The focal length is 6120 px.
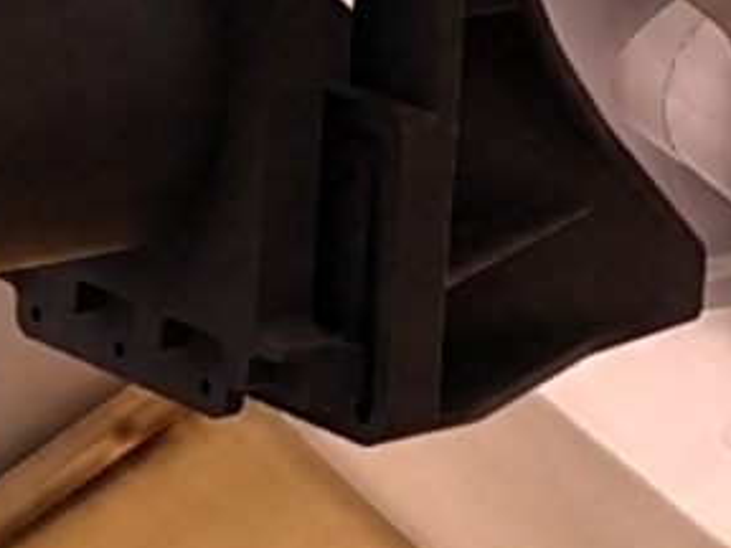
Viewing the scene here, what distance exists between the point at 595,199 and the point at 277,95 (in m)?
0.078

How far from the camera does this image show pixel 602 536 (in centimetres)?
106.7

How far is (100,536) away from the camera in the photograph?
1212mm

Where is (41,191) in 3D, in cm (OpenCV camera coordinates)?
(-4.5, -1.1, 84.7)

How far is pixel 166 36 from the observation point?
0.855 meters

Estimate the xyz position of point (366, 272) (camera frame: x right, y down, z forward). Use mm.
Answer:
(0, 0, 873)

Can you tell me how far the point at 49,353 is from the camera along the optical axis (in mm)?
1213

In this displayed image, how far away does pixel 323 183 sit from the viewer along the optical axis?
0.880 metres

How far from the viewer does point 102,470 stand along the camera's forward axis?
122.3 cm

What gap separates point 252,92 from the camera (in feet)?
2.817

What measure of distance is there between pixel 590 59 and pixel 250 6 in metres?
0.178

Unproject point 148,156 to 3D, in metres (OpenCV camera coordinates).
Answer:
(-0.030, -0.016, 0.857)

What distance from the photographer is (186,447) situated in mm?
1223

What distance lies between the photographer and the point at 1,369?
1.209 m
